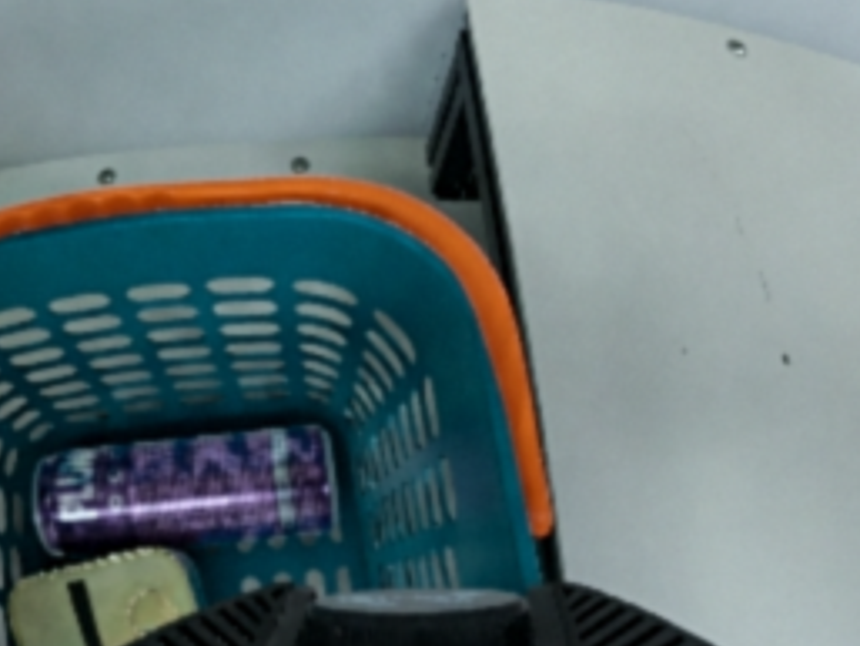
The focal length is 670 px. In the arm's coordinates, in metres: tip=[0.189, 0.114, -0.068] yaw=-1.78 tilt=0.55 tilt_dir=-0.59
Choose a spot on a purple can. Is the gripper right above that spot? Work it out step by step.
Purple can: pixel (299, 473)
Spot straight below the gripper: (418, 629)
Offset right in the image: about -0.031 m
Offset up in the image: about 0.062 m
Image right, in the arm's axes = (cos(yaw), sin(yaw)) = (cos(-1.78), sin(-1.78)) = (-0.208, -0.978)
Image up, in the arm's axes = (-sin(yaw), cos(yaw)) = (0.978, -0.208)
Move = offset right * image right + offset up * image up = -0.031 * (-0.208, -0.978) + 0.062 * (0.978, -0.208) = (0.067, 0.017) m
Goal = tip + move = (0.189, 0.114) + (0.067, 0.017) = (0.256, 0.131) m
Distance to move = sqrt(0.067^2 + 0.017^2) = 0.069 m
Lined up (within 0.02 m)? 0.069 >= 0.02, so no
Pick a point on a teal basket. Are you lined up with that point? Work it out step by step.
Teal basket: pixel (209, 225)
Spot straight below the gripper: (418, 629)
Offset right in the image: about -0.065 m
Offset up in the image: about 0.122 m
Image right, in the arm's axes = (cos(yaw), sin(yaw)) = (cos(-1.78), sin(-1.78)) = (-0.208, -0.978)
Image up, in the arm's axes = (-sin(yaw), cos(yaw)) = (0.978, -0.208)
Move = offset right * image right + offset up * image up = -0.065 * (-0.208, -0.978) + 0.122 * (0.978, -0.208) = (0.133, 0.038) m
Goal = tip + move = (0.189, 0.114) + (0.133, 0.038) = (0.322, 0.152) m
Distance to move = sqrt(0.133^2 + 0.038^2) = 0.138 m
Lined up (within 0.02 m)? 0.138 >= 0.02, so no
